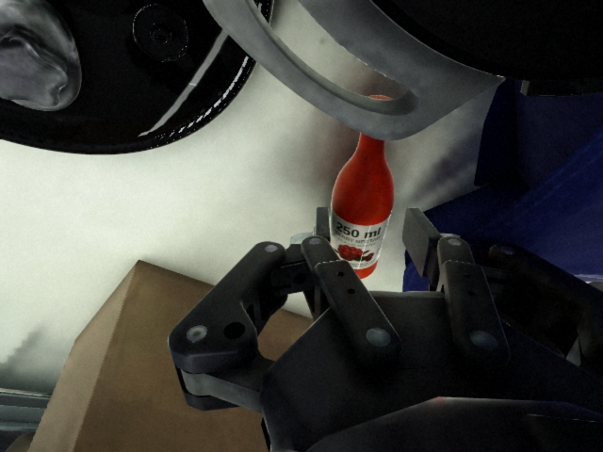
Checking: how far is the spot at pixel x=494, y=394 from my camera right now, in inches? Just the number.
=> 2.6
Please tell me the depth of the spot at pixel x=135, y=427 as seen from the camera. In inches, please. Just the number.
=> 6.0
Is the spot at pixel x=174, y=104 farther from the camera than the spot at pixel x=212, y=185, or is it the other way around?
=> spot at pixel x=212, y=185
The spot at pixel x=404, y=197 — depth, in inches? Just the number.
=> 7.2
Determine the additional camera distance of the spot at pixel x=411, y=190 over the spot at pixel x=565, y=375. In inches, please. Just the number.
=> 4.3
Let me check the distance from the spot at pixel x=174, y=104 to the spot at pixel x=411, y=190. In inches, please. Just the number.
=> 5.3
